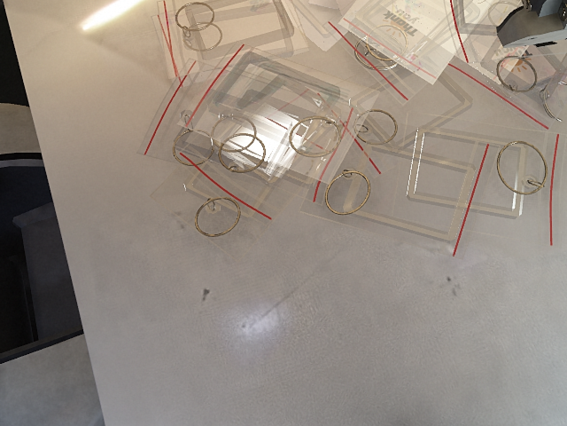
How much distance separates the camera from the bagged keychain at column 245, row 96 in mm? Leave out the unit.
328

Guess how far the surface at column 21, row 413 is from the lens. Answer in mm. Leave out the unit.
677

What distance is the surface at column 1, row 375 from the camera at in mm? Leave out the unit.
690

camera to the surface at column 64, row 264 distance pls
Answer in mm. Leave out the unit.
893

